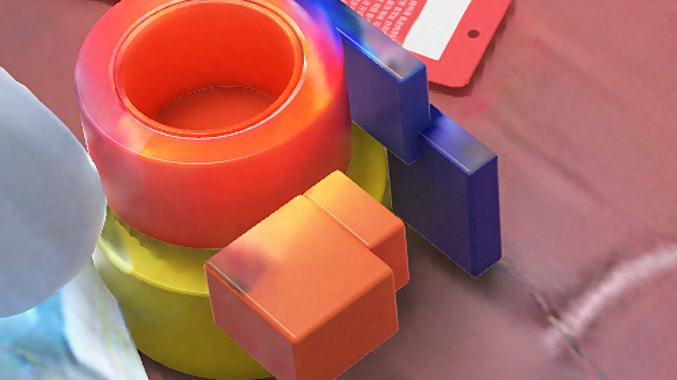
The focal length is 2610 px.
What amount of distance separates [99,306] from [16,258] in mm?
109

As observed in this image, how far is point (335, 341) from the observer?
3.243 feet

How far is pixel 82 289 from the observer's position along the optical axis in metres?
1.098

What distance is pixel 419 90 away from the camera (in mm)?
1064

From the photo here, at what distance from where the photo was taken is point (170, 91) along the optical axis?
3.655ft

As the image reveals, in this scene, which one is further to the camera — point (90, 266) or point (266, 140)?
point (90, 266)

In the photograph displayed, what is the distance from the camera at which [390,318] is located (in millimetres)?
1006

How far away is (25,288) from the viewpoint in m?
1.009

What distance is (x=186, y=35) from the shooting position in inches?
43.16

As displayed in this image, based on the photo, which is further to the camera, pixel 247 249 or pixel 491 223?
pixel 491 223

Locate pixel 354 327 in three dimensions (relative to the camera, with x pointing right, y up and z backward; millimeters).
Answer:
(6, -52, -992)

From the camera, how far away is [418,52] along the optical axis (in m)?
1.206

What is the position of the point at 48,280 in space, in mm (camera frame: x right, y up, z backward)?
(-112, -35, -1004)

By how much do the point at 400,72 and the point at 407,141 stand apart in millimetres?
37

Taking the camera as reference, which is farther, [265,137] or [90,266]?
[90,266]

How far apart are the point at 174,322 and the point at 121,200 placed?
5.5 centimetres

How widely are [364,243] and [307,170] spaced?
6.4cm
